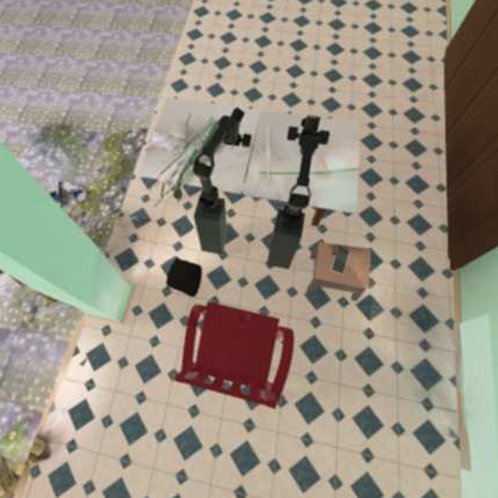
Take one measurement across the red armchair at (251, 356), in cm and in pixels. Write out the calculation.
Actual size ≈ 49.3 cm
Opposite edges: (184, 340), (289, 366)
Size in the image = √((289 − 184)² + (366 − 340)²) = 108 px
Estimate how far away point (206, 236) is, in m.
2.135
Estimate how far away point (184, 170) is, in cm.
203.5
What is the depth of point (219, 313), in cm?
192.9
